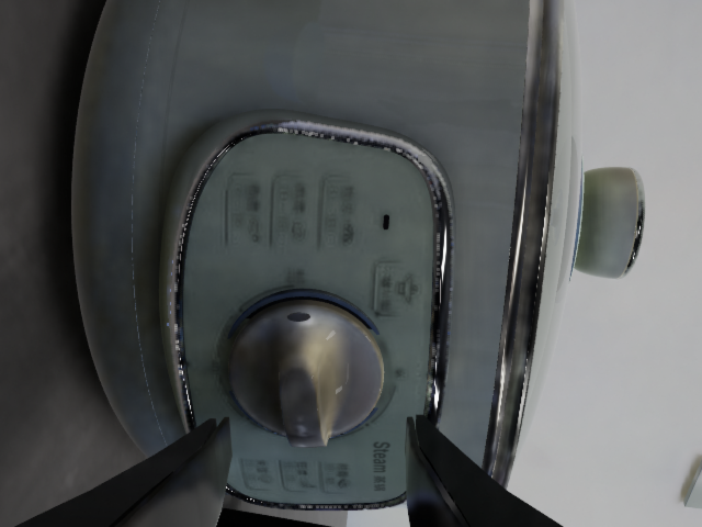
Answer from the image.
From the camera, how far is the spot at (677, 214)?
approximately 59.8 centimetres

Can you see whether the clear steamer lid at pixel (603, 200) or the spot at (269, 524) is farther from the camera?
the spot at (269, 524)

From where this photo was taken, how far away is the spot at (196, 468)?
approximately 11.2 centimetres

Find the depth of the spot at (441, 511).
approximately 9.6 centimetres

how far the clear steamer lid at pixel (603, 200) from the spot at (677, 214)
approximately 41.8 centimetres

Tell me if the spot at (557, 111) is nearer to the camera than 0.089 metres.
no

